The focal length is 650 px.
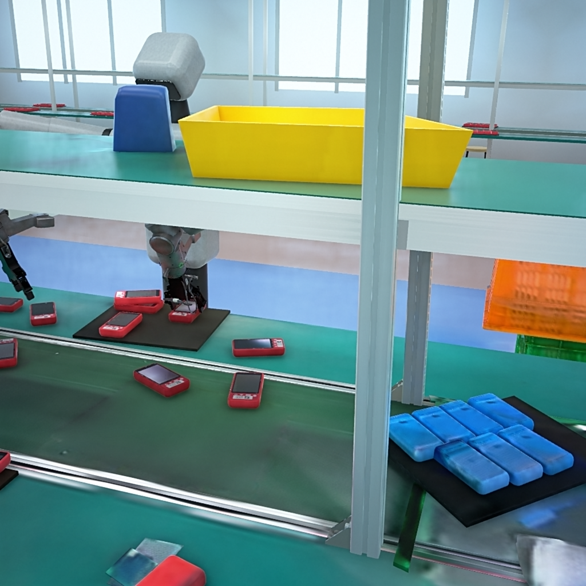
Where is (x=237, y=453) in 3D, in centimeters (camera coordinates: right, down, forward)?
(-9.7, 27.8, 112.4)

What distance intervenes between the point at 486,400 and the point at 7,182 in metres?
0.915

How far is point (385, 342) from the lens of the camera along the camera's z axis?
2.581 feet

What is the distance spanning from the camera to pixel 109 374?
139.4cm

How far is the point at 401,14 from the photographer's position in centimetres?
66.9

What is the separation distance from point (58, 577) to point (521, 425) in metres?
0.792

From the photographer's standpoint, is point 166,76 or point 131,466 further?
point 166,76

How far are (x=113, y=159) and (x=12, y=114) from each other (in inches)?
34.61

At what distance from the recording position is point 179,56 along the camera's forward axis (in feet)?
5.171

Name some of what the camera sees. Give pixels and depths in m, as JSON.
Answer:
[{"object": "yellow bin", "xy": [279, 155], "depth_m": 0.847}, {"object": "terminal", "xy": [260, 344], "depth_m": 1.516}, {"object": "blue case", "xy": [410, 442], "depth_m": 1.102}]

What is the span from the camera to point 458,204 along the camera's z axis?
0.748m

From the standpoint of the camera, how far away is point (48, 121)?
1.738 m

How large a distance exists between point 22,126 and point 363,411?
4.376 ft

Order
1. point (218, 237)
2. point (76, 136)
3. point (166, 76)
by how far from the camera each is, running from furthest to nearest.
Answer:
1. point (218, 237)
2. point (166, 76)
3. point (76, 136)

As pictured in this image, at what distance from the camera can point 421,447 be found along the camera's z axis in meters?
1.087

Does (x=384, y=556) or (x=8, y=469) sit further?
(x=8, y=469)

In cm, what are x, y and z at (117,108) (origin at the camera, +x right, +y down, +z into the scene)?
(-29.3, -30.8, 108.2)

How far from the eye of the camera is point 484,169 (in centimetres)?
100.4
